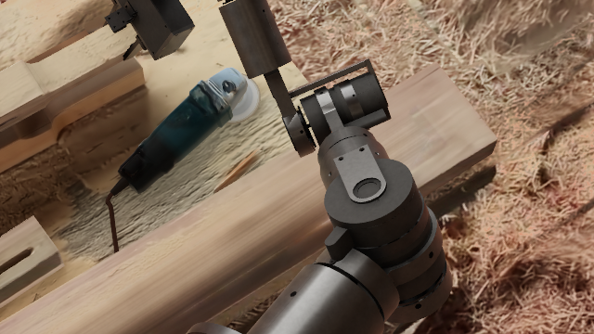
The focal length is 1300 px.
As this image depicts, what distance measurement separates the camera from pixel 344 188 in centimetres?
151.8

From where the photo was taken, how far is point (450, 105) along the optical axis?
7.059 feet

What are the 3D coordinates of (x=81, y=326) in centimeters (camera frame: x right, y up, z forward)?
(-32.6, -24.0, 195.8)

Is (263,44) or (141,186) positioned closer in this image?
(263,44)

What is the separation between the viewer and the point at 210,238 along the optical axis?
6.656 feet

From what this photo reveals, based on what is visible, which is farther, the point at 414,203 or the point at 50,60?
the point at 50,60

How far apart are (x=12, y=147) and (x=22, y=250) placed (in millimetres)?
185

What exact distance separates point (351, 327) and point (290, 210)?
631 millimetres

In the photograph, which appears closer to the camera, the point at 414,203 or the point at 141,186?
the point at 414,203

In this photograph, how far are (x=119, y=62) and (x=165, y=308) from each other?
1.362 feet

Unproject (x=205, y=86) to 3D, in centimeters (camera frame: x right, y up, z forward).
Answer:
(-15.0, 13.1, 212.3)

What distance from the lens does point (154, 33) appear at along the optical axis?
77.31 inches

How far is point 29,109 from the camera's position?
6.687 feet

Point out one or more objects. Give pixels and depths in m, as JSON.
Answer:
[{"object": "teal angle grinder", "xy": [139, 169], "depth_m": 2.081}]

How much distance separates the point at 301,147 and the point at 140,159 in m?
0.331

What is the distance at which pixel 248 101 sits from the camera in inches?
86.28

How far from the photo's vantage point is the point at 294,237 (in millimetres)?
2036

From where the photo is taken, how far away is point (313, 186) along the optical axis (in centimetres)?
207.5
